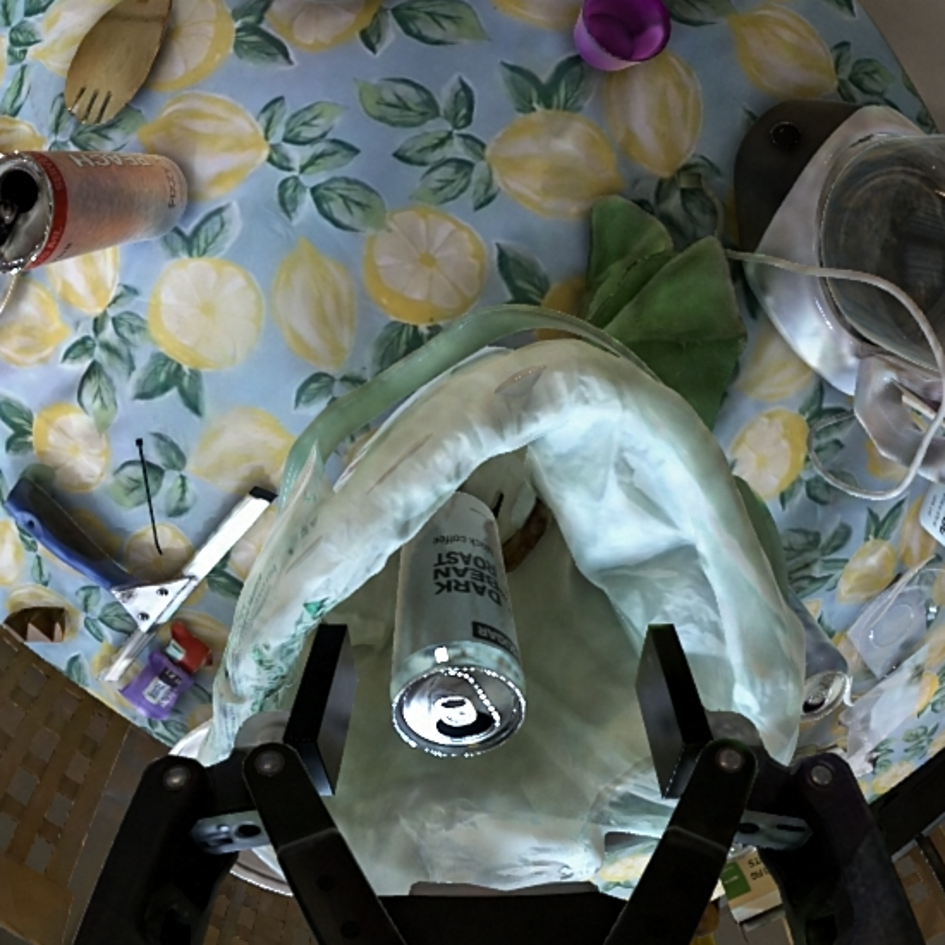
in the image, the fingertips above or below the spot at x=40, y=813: Above
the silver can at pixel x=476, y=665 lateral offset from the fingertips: Left: 0.3 inches
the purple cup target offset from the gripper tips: Right: 3.1 inches, then up: 8.1 inches, then forward: 11.2 inches
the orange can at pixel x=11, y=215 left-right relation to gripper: Left
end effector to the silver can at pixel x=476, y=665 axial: 1.8 inches
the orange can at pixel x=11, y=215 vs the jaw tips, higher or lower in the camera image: Higher
